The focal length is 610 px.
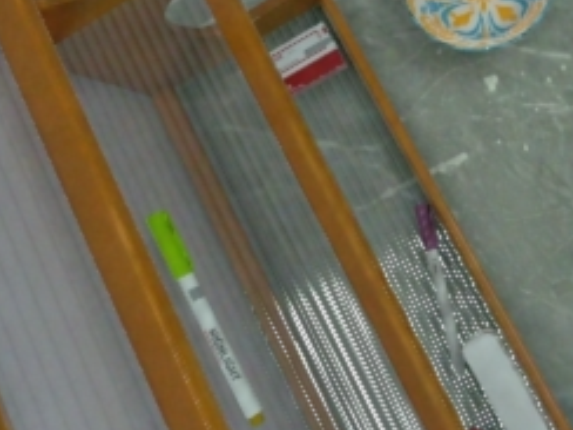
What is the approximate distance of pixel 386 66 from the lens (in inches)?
20.44

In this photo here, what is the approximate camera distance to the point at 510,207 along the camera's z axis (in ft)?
1.56

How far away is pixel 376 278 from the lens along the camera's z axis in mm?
356

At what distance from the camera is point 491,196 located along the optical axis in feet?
1.58

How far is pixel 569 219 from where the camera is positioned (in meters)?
0.46

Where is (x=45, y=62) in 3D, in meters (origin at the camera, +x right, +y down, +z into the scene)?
(-0.093, -0.063, 0.274)

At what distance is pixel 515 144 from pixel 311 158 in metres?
0.20

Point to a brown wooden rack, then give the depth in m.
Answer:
(106, 90), 0.435 m

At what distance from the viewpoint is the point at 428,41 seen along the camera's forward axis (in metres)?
0.51

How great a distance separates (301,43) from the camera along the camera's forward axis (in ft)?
1.71

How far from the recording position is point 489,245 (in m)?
0.48

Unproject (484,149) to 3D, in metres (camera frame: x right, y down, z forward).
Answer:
(0.167, -0.054, 0.484)
